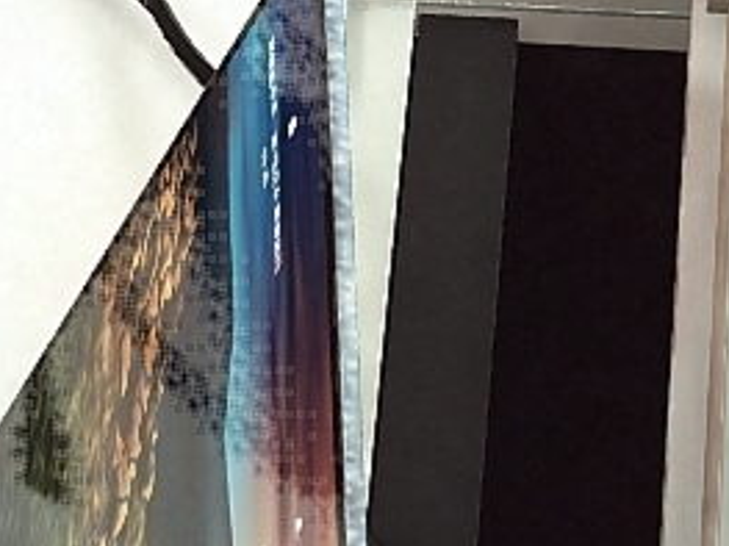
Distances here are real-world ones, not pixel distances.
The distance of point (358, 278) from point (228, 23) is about 2.9 inches.
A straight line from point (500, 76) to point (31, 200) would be 4.6 inches long.
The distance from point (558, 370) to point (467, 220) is 5.4 inches.
